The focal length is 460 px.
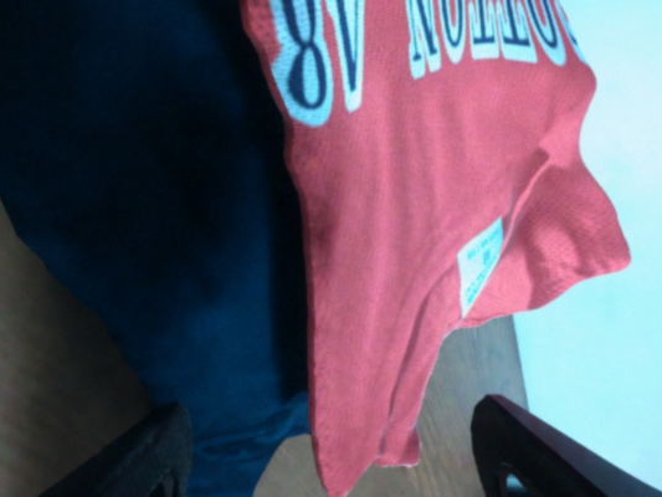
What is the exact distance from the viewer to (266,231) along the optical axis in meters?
0.176

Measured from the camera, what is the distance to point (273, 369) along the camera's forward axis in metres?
0.191

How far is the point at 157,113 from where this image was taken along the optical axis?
0.463 ft

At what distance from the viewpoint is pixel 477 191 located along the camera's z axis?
7.89 inches

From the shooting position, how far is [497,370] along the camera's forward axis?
781 mm

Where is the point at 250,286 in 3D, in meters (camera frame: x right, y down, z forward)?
(-0.032, 0.015, 0.180)

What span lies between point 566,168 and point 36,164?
23.2cm

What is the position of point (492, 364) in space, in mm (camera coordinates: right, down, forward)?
(263, 189, 751)

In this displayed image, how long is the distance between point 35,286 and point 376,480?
39.2 centimetres

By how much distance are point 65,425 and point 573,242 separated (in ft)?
0.872

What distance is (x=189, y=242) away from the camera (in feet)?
0.515

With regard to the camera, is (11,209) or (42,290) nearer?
(11,209)

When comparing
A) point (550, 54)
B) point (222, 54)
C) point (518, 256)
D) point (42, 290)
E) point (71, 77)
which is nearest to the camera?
point (71, 77)

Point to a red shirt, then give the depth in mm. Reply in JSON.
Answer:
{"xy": [457, 95], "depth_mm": 183}

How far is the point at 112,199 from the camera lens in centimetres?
13.2

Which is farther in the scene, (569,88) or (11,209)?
(569,88)

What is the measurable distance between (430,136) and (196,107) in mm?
84

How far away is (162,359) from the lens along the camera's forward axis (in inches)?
6.32
